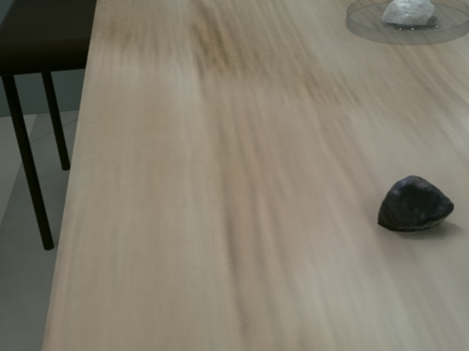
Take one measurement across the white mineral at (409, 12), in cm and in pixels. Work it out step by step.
Real size ~ 3.0 cm
Edges: (392, 1), (426, 23)
Apparent size = sqrt((426 - 392)**2 + (23 - 1)**2) = 40 px
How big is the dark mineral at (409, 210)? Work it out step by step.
Real size ~ 2.8 cm
Edges: (390, 230), (434, 186)
Apparent size = sqrt((434 - 390)**2 + (230 - 186)**2) = 62 px
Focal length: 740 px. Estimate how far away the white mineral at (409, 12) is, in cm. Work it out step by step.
Depth = focal length * real size / apparent size = 740 * 3.0 / 40 = 55.5 cm
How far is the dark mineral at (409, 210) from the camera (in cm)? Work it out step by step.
Depth = focal length * real size / apparent size = 740 * 2.8 / 62 = 33.4 cm
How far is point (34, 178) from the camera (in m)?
1.482
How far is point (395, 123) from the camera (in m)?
0.415
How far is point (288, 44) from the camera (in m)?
0.525
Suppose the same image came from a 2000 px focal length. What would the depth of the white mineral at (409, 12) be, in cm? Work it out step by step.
Depth = focal length * real size / apparent size = 2000 * 3.0 / 40 = 150.0 cm
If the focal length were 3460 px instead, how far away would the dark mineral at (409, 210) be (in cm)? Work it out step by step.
Depth = focal length * real size / apparent size = 3460 * 2.8 / 62 = 156.3 cm
